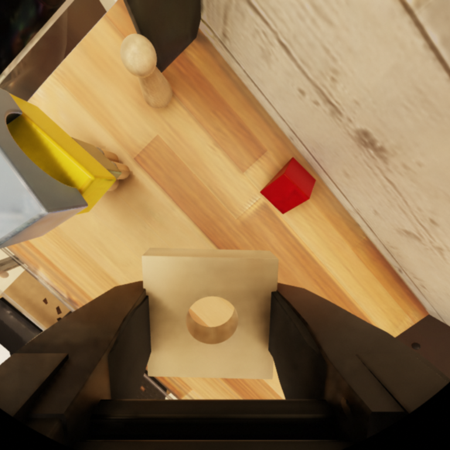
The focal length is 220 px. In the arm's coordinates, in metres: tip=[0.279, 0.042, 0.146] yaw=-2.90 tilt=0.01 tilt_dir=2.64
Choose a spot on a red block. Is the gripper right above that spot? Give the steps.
Red block: at (287, 183)
Spot straight below the gripper: (207, 235)
Offset right in the image ≈ 0.063 m
Offset up in the image ≈ 0.046 m
Image right, in the arm's axes = (cos(yaw), sin(yaw)) = (cos(-2.90), sin(-2.90)) = (-0.971, -0.239)
Image up, in the arm's axes = (-sin(yaw), cos(yaw)) = (0.239, -0.971)
Move = offset right × image right + offset up × image up = 0.063 × (-0.971, -0.239) + 0.046 × (0.239, -0.971) = (-0.050, -0.060) m
New position = tip + move = (0.279, 0.042) + (-0.050, -0.060) = (0.229, -0.018) m
Distance to move = √((-0.050)² + (-0.060)²) = 0.078 m
Lined up (within 0.02 m)? 0.078 ≥ 0.02, so no
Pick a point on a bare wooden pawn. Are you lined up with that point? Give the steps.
Bare wooden pawn: at (132, 57)
Spot straight below the gripper: (207, 235)
Offset right in the image ≈ -0.042 m
Offset up in the image ≈ 0.113 m
Image right, in the arm's axes = (cos(yaw), sin(yaw)) = (cos(-2.90), sin(-2.90)) = (-0.971, -0.239)
Image up, in the arm's axes = (-sin(yaw), cos(yaw)) = (0.239, -0.971)
Move = offset right × image right + offset up × image up = -0.042 × (-0.971, -0.239) + 0.113 × (0.239, -0.971) = (0.068, -0.100) m
New position = tip + move = (0.279, 0.042) + (0.068, -0.100) = (0.347, -0.058) m
Distance to move = √(0.068² + (-0.100)²) = 0.121 m
Lined up (within 0.02 m)? 0.121 ≥ 0.02, so no
